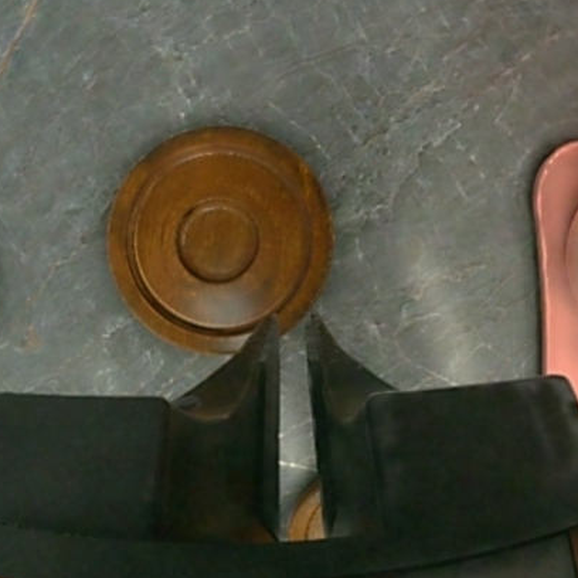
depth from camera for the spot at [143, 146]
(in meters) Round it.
0.20 m

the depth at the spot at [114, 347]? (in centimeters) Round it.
22 cm

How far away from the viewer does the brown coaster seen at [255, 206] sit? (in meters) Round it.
0.20 m

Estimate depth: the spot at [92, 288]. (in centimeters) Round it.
22 cm

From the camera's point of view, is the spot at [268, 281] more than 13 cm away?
yes

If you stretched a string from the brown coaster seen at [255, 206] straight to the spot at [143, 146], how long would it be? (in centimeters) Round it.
7 cm

